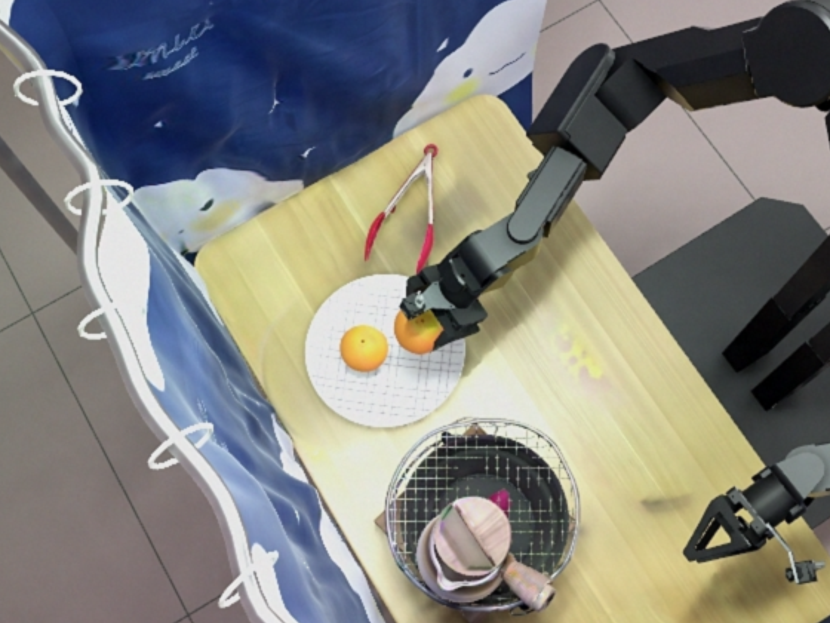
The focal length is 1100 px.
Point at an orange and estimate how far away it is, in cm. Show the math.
Location: (363, 358)
Edges: (347, 331), (380, 364)
Apparent size = √((380 - 347)² + (364 - 331)²) = 47 px
Real size ≈ 7.5 cm
Distance = focal length · real size / apparent size = 1100 · 7.5 / 47 = 175.5 cm
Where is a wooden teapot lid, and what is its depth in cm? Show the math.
Location: (479, 528)
Edges: (473, 497), (473, 577)
Apparent size = 577 - 497 = 80 px
Real size ≈ 9.8 cm
Distance = focal length · real size / apparent size = 1100 · 9.8 / 80 = 134.8 cm
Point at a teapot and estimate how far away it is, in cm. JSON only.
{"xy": [476, 586], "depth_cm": 139.2}
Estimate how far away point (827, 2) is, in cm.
120.8
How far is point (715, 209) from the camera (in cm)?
260.8
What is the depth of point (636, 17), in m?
2.779
